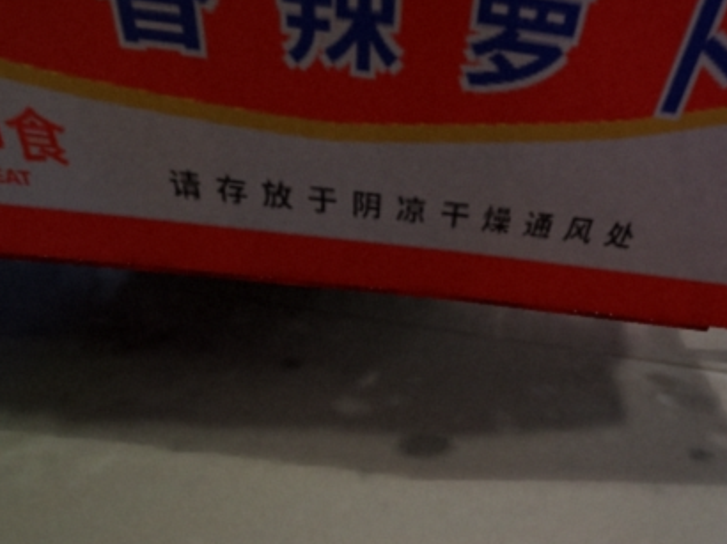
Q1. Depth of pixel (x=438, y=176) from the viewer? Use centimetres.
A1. 16.3 cm

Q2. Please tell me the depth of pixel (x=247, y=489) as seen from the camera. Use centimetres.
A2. 17.9 cm

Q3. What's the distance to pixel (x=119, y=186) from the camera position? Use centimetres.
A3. 18.5 cm

